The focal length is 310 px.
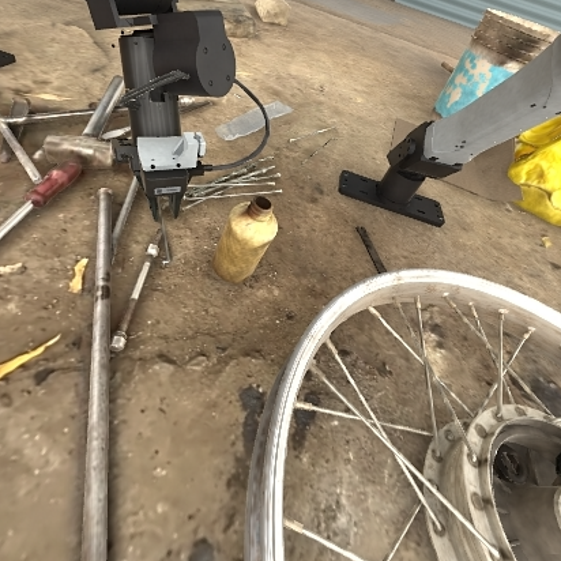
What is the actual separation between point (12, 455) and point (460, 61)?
3.750ft

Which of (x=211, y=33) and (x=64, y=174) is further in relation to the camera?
(x=64, y=174)

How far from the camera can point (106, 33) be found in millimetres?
686

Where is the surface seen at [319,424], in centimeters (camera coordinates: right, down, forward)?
(3.3, 12.3, 31.1)

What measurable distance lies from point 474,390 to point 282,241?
282mm

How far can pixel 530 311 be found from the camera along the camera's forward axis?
367mm

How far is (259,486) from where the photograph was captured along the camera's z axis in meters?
0.242

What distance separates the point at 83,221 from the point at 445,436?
451 mm

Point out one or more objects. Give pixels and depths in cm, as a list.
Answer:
- club hammer (91, 150): 39.3 cm
- small bottle (255, 226): 30.8 cm
- long metal rod (97, 546): 21.5 cm

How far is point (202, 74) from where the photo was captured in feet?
0.806

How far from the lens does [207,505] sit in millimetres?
255

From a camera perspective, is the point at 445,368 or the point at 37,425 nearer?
the point at 37,425

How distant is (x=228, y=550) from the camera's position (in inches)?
9.71

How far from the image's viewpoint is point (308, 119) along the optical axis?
69.3 centimetres

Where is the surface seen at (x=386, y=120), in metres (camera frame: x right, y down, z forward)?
(0.288, -0.454, 0.807)

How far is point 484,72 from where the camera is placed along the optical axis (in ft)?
2.405

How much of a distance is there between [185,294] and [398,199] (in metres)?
0.401

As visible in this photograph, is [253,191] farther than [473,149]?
Yes
